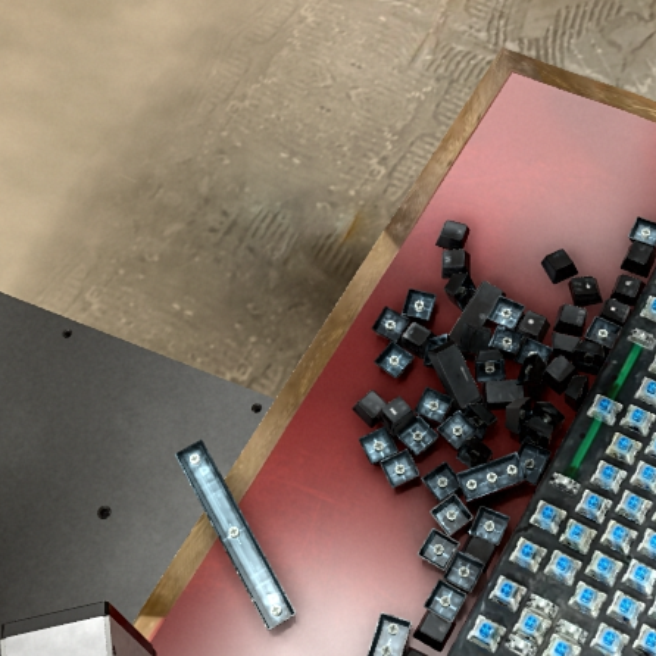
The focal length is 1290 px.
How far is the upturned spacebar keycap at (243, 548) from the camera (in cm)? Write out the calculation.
True size ≈ 11.8 cm
Edges: (188, 445), (282, 622)
Size in pixels = √((282 - 188)² + (622 - 445)²) = 200 px
Depth = focal length · true size / size in pixels = 1290 · 11.8 / 200 = 76.1 cm
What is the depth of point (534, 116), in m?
0.868
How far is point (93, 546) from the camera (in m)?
1.145
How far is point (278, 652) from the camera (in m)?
0.701
